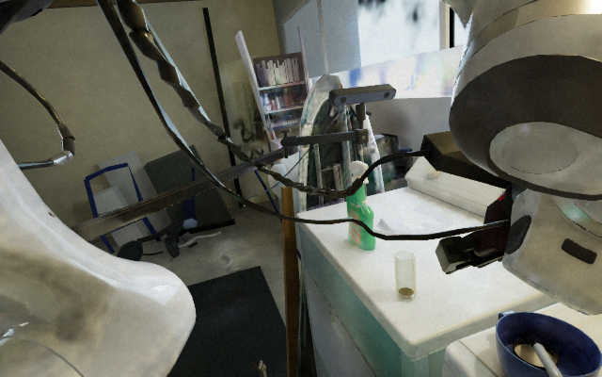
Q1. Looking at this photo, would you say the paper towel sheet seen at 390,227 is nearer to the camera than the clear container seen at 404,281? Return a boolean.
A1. false

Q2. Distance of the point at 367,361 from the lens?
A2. 81.3 centimeters

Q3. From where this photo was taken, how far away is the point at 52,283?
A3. 20.2 centimeters

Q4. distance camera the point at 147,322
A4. 24.3 centimeters

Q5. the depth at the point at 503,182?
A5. 28.7 centimeters

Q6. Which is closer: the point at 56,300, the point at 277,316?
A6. the point at 56,300

